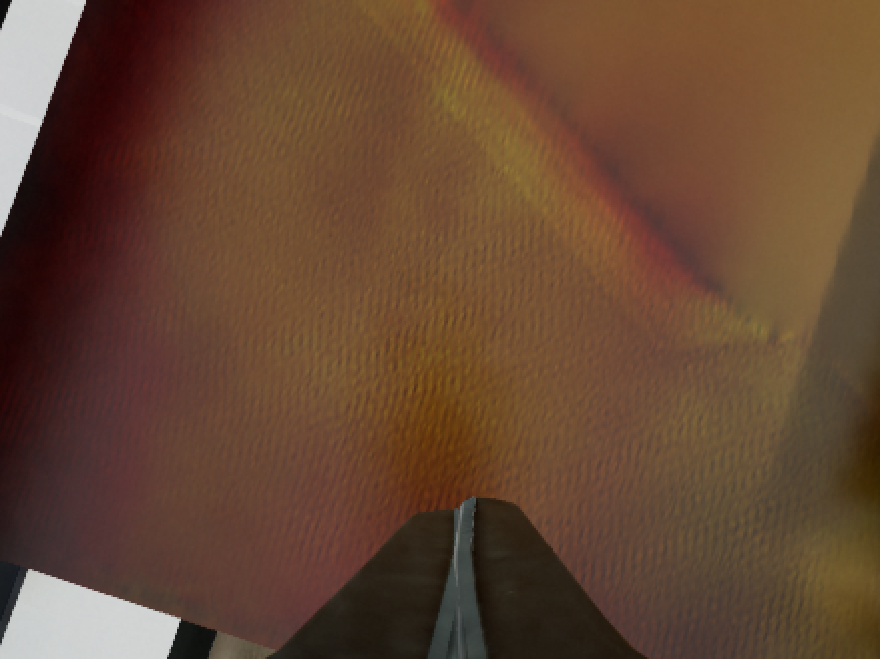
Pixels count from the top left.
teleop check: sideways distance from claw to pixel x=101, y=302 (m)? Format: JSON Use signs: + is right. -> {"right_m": -0.141}
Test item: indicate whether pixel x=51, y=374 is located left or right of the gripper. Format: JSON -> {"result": "left"}
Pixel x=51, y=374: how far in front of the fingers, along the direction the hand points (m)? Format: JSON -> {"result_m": 0.247}
